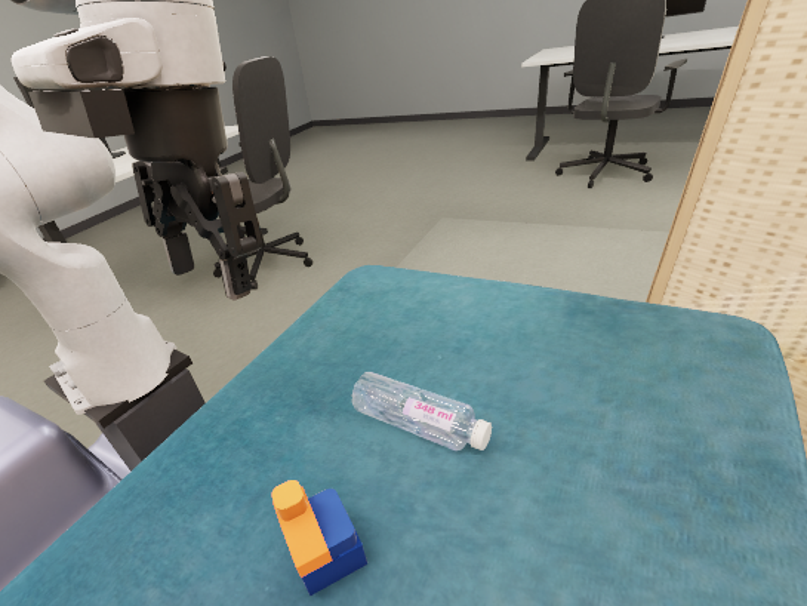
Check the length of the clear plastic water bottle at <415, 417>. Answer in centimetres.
16.3
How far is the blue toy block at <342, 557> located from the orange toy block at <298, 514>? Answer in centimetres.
6.1
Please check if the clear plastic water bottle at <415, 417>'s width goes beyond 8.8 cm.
nope
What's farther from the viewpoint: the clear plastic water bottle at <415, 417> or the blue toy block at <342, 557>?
clear plastic water bottle
